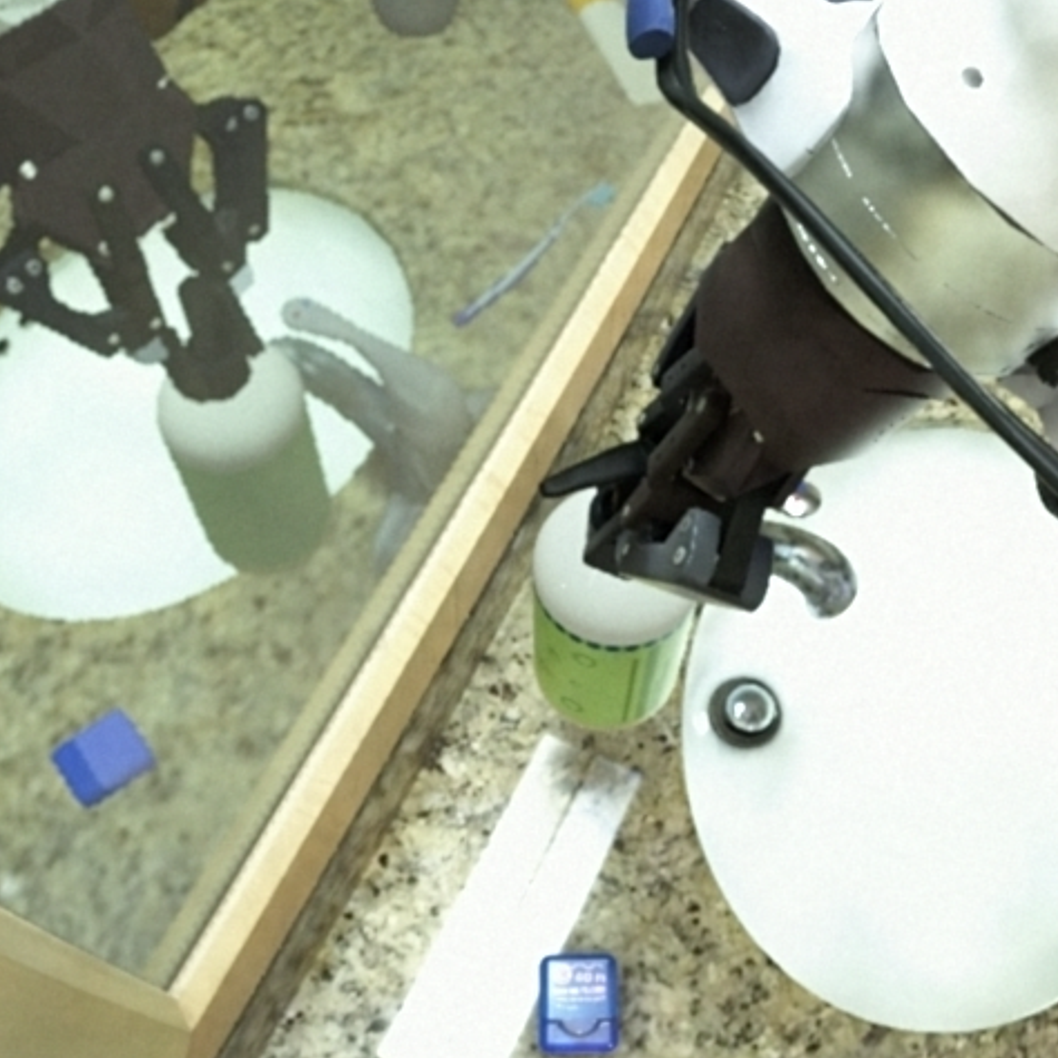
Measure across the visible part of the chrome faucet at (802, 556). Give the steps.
True size ~ 6.7 cm
Edge pixels: (771, 520), (849, 609)
Size in the image = sqrt((849 - 771)**2 + (609 - 520)**2) = 118 px
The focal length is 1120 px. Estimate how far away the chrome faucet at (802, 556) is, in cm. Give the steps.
Distance = focal length * true size / size in the image = 1120 * 6.7 / 118 = 63.6 cm
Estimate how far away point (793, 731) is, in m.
0.773
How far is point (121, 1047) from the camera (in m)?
0.331
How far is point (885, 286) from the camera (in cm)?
19.2
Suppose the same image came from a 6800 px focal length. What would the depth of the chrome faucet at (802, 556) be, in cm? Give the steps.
Distance = focal length * true size / size in the image = 6800 * 6.7 / 118 = 386.1 cm
